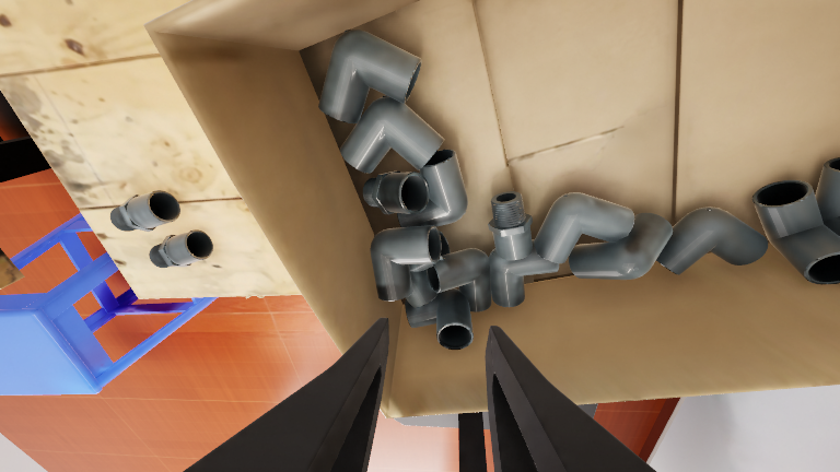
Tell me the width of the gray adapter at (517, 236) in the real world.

approx. 0.028m

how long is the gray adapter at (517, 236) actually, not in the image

approx. 0.047m

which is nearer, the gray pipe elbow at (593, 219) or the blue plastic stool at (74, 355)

the gray pipe elbow

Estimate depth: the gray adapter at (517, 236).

approx. 0.214m

